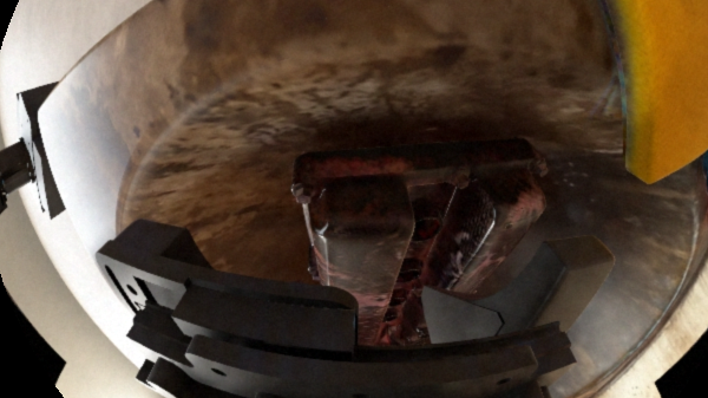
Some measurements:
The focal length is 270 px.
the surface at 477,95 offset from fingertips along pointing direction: 3.8 cm
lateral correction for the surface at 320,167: left
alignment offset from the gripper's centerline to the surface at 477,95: 6.6 cm to the right, 10.9 cm up
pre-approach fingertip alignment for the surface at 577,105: 12.1 cm to the right, 11.3 cm up
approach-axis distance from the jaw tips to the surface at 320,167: 3.5 cm
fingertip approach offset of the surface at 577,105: 1.2 cm
